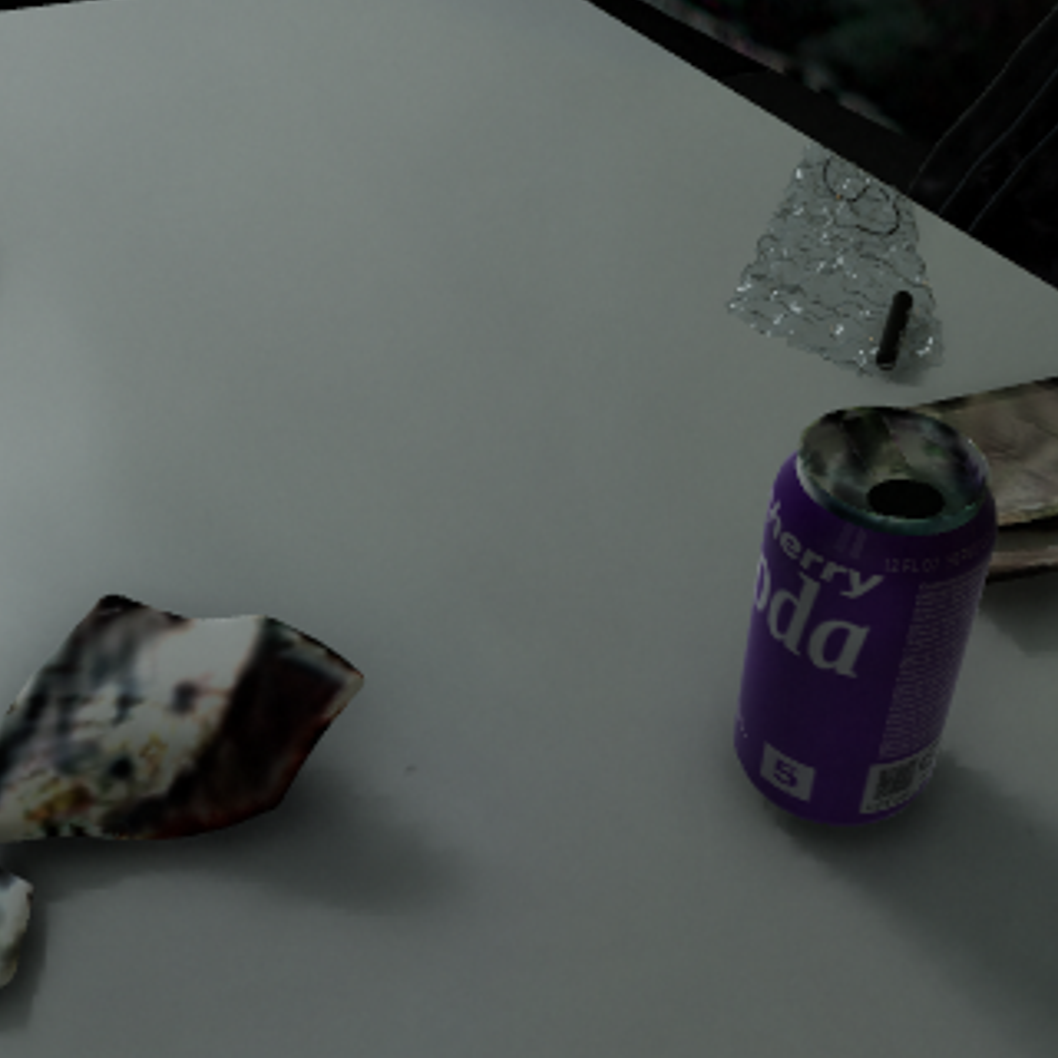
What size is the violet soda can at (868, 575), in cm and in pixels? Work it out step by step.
Physical size ≈ 12.9 cm
Edge pixels: (807, 819), (910, 409)
Size in the image = √((910 − 807)² + (819 − 409)²) = 423 px
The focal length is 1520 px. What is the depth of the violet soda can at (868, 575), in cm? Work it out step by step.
Distance from the camera = focal length × physical size / size in the image = 1520 × 12.9 / 423 = 46.4 cm
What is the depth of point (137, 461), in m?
0.585
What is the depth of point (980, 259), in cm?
78.9
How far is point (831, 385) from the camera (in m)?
0.679
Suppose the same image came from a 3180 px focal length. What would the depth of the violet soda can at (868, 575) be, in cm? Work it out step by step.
Distance from the camera = focal length × physical size / size in the image = 3180 × 12.9 / 423 = 97.0 cm
